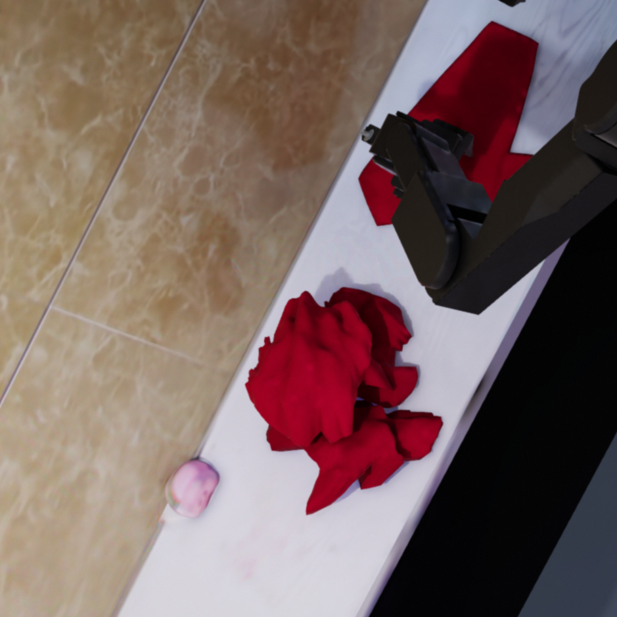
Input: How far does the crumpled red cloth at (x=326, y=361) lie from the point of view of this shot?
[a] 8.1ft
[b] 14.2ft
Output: [a]
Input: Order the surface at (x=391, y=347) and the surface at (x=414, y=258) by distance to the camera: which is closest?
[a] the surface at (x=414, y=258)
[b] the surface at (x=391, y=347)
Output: [a]
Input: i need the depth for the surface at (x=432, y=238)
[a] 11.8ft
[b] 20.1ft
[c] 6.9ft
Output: [c]
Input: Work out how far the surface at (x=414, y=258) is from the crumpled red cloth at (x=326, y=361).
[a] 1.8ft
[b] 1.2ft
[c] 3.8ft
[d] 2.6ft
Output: [b]
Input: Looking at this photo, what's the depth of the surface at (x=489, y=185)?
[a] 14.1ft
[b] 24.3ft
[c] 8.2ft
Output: [c]
